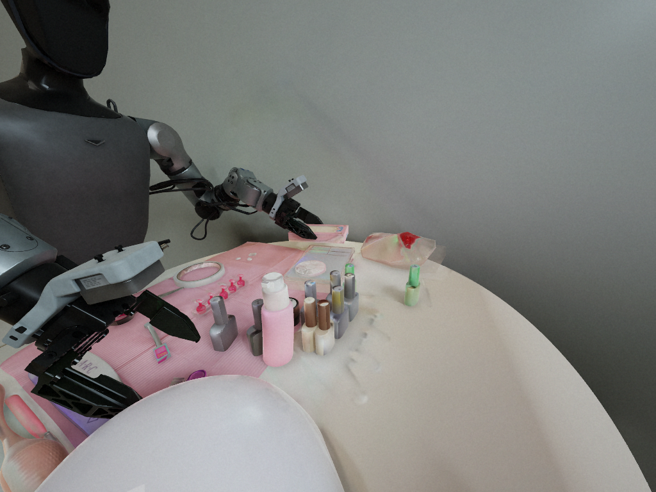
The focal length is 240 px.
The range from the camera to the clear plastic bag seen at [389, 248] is 51.7 cm.
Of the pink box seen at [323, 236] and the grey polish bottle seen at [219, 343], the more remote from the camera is the pink box.
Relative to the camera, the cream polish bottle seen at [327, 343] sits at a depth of 29.9 cm.
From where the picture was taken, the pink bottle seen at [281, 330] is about 26.8 cm away.
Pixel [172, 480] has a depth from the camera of 10.7 cm.
